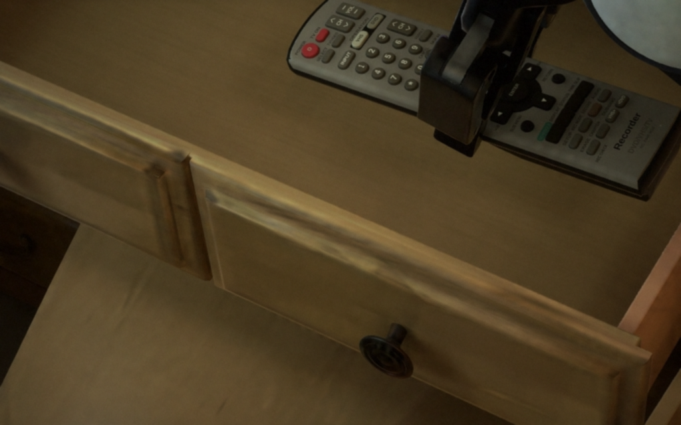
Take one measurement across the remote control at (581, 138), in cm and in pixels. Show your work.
True size ≈ 4.9 cm
Edges: (569, 175), (601, 81)
Size in the image = √((601 - 569)² + (175 - 81)²) = 99 px
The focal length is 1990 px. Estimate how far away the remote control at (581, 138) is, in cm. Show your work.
Distance = focal length × true size / size in the image = 1990 × 4.9 / 99 = 98.5 cm
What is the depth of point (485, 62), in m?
0.86
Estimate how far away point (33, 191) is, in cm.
111.3
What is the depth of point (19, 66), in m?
1.18
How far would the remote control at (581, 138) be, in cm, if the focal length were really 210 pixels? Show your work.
Distance = focal length × true size / size in the image = 210 × 4.9 / 99 = 10.4 cm
